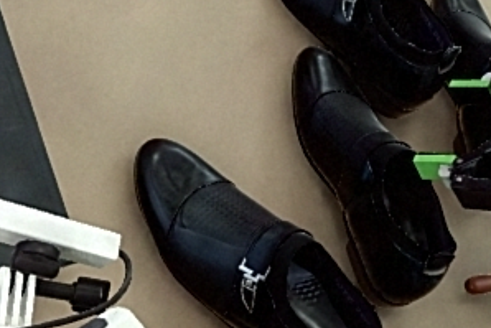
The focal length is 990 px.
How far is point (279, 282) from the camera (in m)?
0.785
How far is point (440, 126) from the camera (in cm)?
105.6
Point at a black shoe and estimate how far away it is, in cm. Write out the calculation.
Position in the image: (256, 262)
Opposite edges: (208, 309), (293, 224)
Span in the image = sqrt((293 - 208)**2 + (309 - 224)**2) = 120 px
True span ~ 10.3 cm
Distance = focal length * true span / span in the image = 990 * 10.3 / 120 = 85.0 cm
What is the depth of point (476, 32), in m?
1.044
